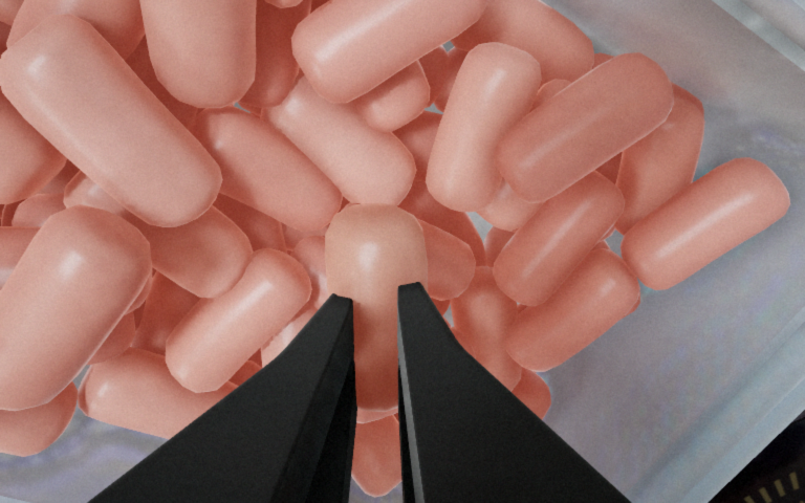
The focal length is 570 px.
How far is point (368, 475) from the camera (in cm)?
15.7
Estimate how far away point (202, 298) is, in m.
0.134
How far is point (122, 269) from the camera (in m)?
0.093
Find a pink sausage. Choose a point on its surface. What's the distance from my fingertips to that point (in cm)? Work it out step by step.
Where the fingertips would meet: pixel (378, 302), depth ≈ 11.3 cm
Pink sausage: pixel (57, 100), depth ≈ 8.9 cm
Ahead = object depth − fingertip depth = 8.9 − 11.3 = -2.4 cm
Right of the fingertips ≈ -5.0 cm
Down from the fingertips ≈ -3.4 cm
Straight-line distance = √(ahead² + right² + down²) = √((-2.4)² + (-5.0)² + (-3.4)²) = 6.5 cm
